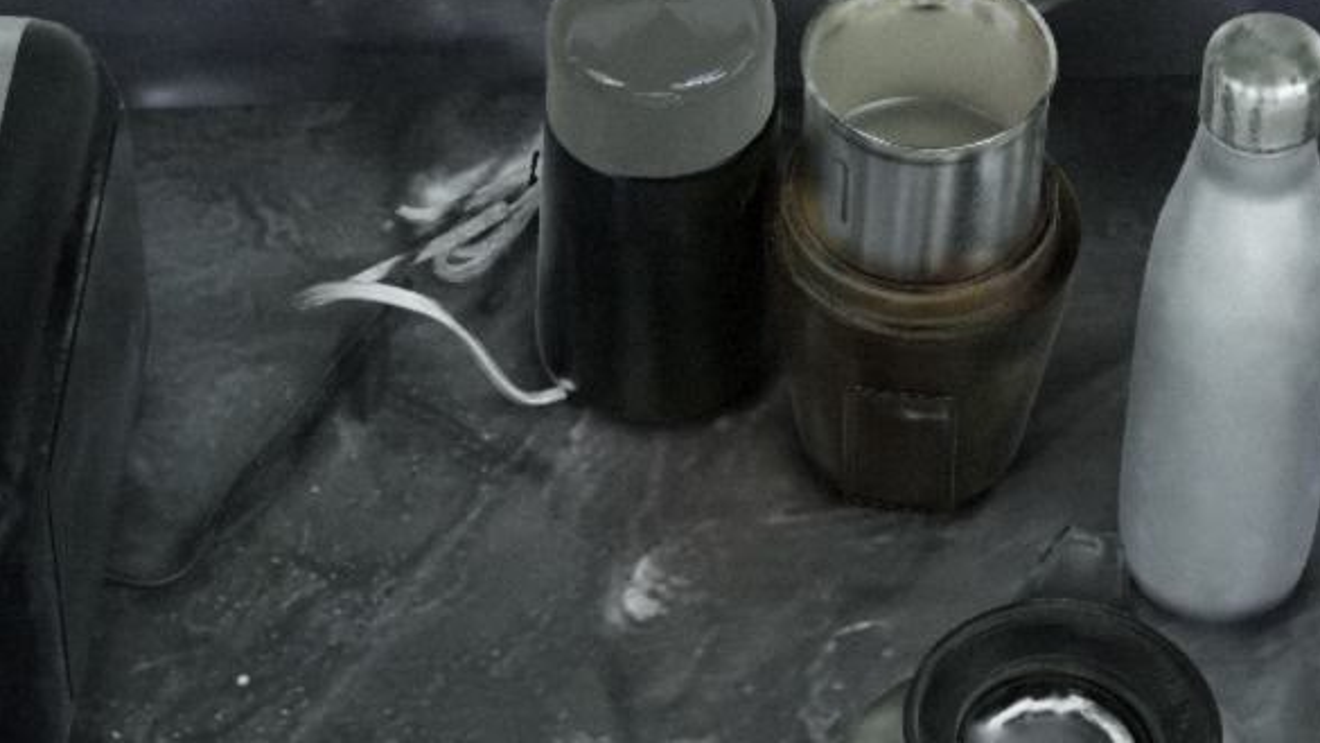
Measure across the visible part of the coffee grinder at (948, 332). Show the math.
True size ≈ 9.8 cm
Edges: (776, 319), (1053, 340)
Apparent size = sqrt((1053 - 776)^2 + (340 - 319)^2) = 278 px
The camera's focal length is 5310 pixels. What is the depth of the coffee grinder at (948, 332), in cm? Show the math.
Depth = focal length * true size / apparent size = 5310 * 9.8 / 278 = 187.2 cm
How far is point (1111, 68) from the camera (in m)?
2.09
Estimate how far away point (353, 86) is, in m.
2.07
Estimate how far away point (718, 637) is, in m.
1.90
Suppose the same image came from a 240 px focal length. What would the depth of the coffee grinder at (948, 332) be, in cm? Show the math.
Depth = focal length * true size / apparent size = 240 * 9.8 / 278 = 8.5 cm
